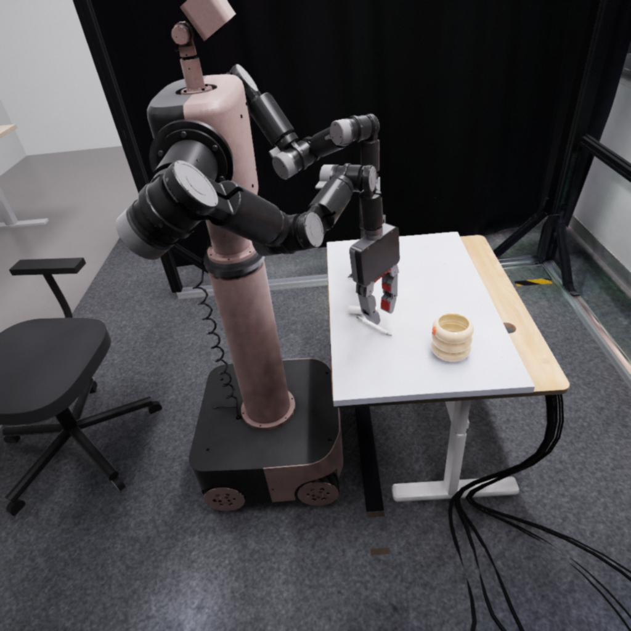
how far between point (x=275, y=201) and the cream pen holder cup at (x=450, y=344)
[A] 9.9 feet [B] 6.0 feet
B
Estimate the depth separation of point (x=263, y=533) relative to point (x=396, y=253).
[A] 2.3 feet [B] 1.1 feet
B
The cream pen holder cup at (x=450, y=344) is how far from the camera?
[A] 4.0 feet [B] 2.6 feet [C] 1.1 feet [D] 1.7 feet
A
